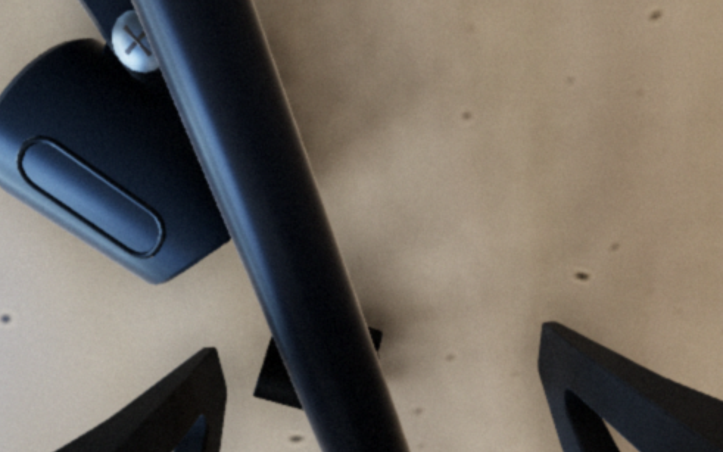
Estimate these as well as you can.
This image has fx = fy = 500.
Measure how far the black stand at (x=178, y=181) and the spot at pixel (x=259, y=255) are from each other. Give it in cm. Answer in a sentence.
The distance separating the black stand at (x=178, y=181) and the spot at pixel (x=259, y=255) is roughly 2.3 cm.
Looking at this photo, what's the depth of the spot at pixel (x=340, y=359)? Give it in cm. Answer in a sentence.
The estimated depth of the spot at pixel (x=340, y=359) from the camera is 7.8 cm.
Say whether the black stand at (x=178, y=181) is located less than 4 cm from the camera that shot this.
No
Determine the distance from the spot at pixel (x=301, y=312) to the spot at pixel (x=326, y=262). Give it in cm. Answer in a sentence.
The spot at pixel (x=301, y=312) and the spot at pixel (x=326, y=262) sit about 0.8 cm from each other.
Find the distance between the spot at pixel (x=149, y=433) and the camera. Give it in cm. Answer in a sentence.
Seen from the camera, the spot at pixel (x=149, y=433) lies at a depth of 7.9 cm.
